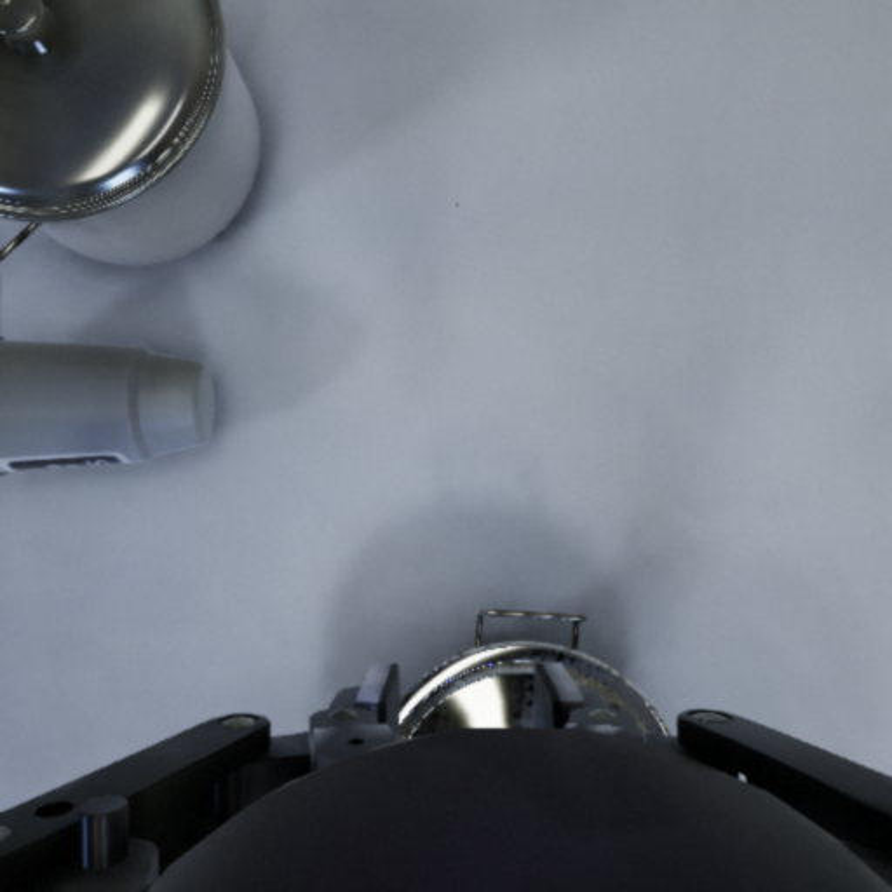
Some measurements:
The gripper must shift which way to line up with the steel pot near <527, 615>, left or right? Tell me briefly.

Right, I think.

The point at <682, 352>, left or right of the fingertips, and how much? Round it. Tell me briefly.

Just about 8 centimeters to the right.

How should I move, left or right, to get my gripper in line with the point at <408, 159>? Tell me briefly.

Hmm, left.

Camera distance of the steel pot near <527, 615>? Round it. Answer in a sentence.

I'd estimate 22 centimeters.

how much distance between gripper fingers and the point at <500, 197>
Round it. Answer in a sentence.

I estimate 18 centimeters.

How far is it, along the gripper's heading, from the fingertips to the point at <682, 352>? Round it. Tell me briefly.

The point at <682, 352>: 8 centimeters.

